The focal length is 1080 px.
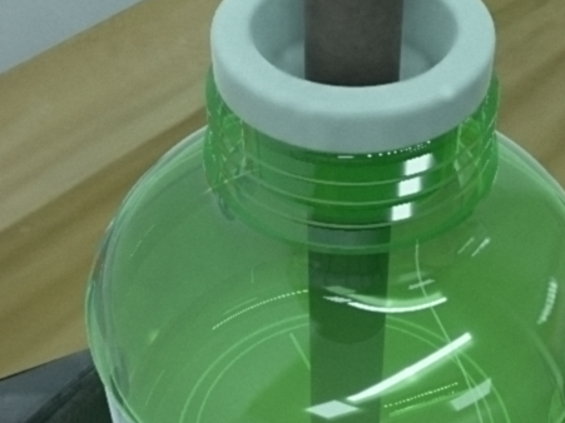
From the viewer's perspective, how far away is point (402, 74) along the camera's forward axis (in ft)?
0.270

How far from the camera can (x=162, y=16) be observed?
1.138 feet

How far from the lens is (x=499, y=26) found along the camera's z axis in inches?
13.38

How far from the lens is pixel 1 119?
0.311 meters

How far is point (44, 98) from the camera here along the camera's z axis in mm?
318

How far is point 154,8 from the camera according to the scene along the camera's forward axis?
35.0cm

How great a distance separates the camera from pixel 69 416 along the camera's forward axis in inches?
3.43

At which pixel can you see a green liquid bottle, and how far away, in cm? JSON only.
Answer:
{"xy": [385, 402], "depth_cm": 7.6}
